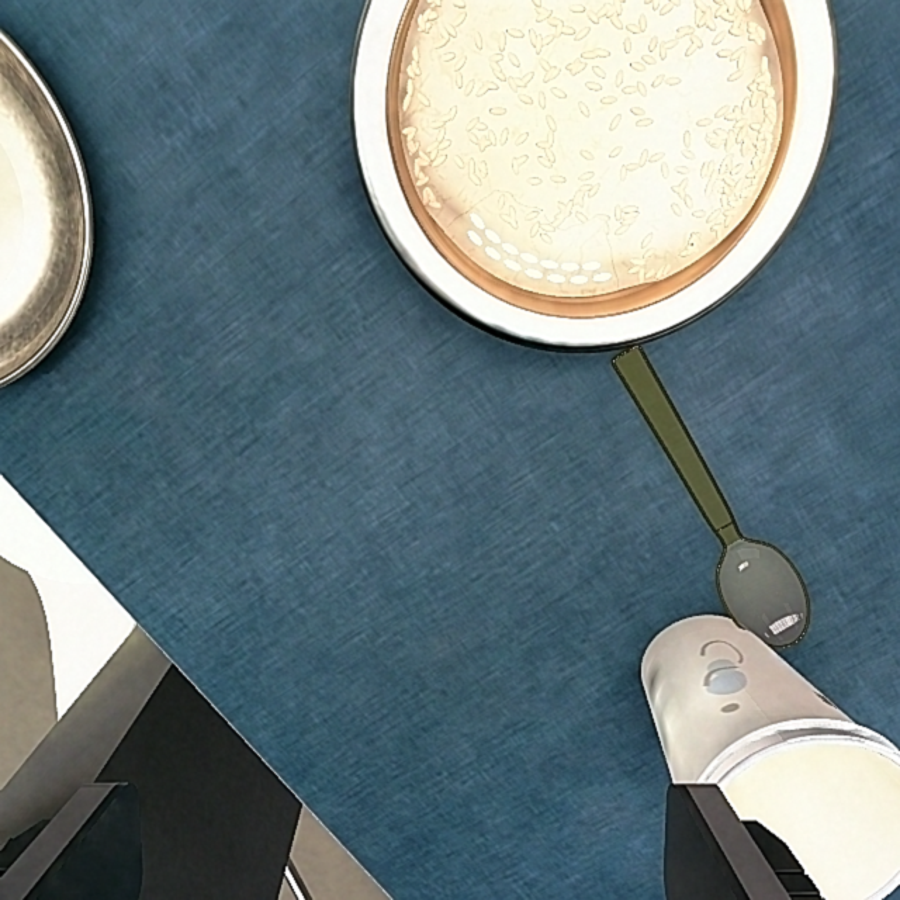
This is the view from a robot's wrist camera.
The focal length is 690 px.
aligned with the metal bowl near [431, 252] within 5 centimetres? Answer yes or no. no
Estimate the distance from the fingertips to the white paper cup near [744, 699]. Tell me briefly. approx 14.8 centimetres
To point directly at the spot at pixel [681, 65], which way does the arm need to shift in the wrist camera view, upward or downward? Tell me briefly. Needs to go up.
Which way is the spoon near [753, 574] from the gripper, left or right? Tell me briefly. right
Along the gripper's pointing direction, would the spoon near [753, 574] lie beyond a 38 centimetres advance? Answer yes or no. no
Distance the end effector must still advance to draw even with the metal bowl near [431, 252]? Tell me briefly. The metal bowl near [431, 252] is 10.1 centimetres ahead.
Which way is the spot at pixel [868, 627] from the gripper, left or right? Tell me briefly. Right, I think.
teleop check: sideways distance from claw to the spot at pixel [681, 65]? Tell me briefly. Estimate: 7.6 centimetres to the right.
